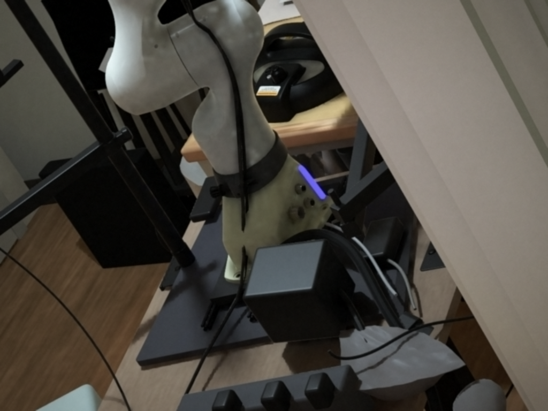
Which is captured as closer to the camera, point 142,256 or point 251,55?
point 251,55

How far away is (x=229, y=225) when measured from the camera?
3.19m

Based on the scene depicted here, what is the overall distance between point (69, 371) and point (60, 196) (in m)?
0.45

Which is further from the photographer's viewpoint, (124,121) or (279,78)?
(124,121)

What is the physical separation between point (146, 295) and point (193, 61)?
1.94 metres

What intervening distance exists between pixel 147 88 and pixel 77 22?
1.65 m

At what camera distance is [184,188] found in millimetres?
4894

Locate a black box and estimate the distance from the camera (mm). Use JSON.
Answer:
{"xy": [305, 307], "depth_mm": 2964}

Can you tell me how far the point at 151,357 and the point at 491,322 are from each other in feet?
5.40

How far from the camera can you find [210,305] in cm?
320.5

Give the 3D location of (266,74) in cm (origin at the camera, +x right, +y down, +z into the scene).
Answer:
(-1.3, -23.9, 374.0)

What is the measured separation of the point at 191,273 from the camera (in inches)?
131.13

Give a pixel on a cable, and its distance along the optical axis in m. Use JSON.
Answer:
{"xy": [348, 305], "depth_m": 2.980}

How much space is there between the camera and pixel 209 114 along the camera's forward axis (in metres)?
3.14

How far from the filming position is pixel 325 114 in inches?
143.75

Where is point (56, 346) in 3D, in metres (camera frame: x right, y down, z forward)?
(-0.527, 0.342, 4.966)

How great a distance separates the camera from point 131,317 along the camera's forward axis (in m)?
4.90

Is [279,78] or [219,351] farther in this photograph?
[279,78]

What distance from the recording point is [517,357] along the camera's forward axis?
5.290ft
